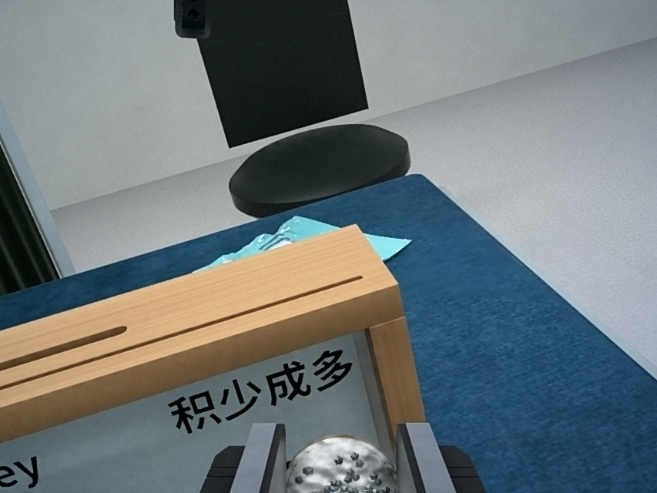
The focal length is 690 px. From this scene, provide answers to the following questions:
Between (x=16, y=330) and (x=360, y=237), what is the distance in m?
0.114

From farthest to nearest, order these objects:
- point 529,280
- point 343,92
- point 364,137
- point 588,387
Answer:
point 343,92 > point 364,137 > point 529,280 > point 588,387

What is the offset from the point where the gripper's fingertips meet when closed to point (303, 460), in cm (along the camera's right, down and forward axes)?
(-0.8, -0.2, 0.5)

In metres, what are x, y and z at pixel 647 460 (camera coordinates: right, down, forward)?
(0.187, 0.126, 0.414)

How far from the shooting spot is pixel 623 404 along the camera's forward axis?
45.7 centimetres

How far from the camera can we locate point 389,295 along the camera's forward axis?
19.5cm

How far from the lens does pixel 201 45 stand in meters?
1.753

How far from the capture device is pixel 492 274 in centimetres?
63.0

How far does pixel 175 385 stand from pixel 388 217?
60.5 cm

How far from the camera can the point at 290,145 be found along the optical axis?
180.9 centimetres

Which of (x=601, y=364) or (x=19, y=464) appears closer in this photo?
(x=19, y=464)

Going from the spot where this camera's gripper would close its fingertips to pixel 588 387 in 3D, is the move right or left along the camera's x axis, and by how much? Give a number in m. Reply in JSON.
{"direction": "right", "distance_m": 0.174}

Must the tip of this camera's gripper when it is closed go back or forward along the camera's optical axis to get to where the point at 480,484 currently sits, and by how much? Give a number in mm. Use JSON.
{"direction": "back", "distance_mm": 18}

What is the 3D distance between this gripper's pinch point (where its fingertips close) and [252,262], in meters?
0.095

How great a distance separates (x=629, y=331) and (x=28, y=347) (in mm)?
1703

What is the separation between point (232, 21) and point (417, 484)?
1756 mm

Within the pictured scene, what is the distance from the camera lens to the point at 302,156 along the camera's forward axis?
5.585ft

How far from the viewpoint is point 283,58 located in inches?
71.37

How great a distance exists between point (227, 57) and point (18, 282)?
37.33 inches

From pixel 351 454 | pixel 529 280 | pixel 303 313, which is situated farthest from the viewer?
pixel 529 280

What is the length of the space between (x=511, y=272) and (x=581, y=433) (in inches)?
8.15

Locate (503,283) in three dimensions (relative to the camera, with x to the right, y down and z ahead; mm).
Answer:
(153, 32, 614)

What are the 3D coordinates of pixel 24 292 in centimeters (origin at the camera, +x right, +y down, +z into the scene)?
(-36.3, 5.5, 81.8)

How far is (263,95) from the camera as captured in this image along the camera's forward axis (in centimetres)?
183.9

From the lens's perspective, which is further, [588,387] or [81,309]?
[588,387]

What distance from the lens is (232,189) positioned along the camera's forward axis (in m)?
1.690

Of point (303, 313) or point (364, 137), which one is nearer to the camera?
point (303, 313)
